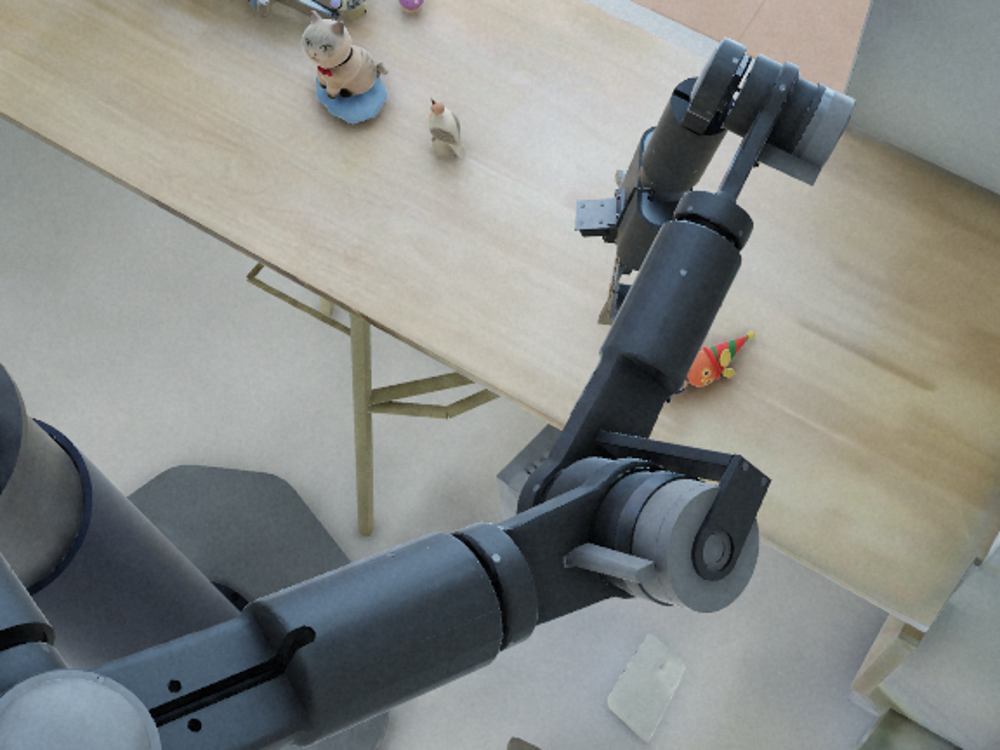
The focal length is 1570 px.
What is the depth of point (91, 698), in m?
0.779
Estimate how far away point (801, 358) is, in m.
1.421
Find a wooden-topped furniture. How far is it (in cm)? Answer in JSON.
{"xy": [361, 410], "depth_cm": 186.3}
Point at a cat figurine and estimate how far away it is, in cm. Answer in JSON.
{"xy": [361, 87], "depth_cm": 152.2}
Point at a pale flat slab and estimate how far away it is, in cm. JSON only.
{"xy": [658, 674], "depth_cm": 200.6}
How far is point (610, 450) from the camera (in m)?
1.011
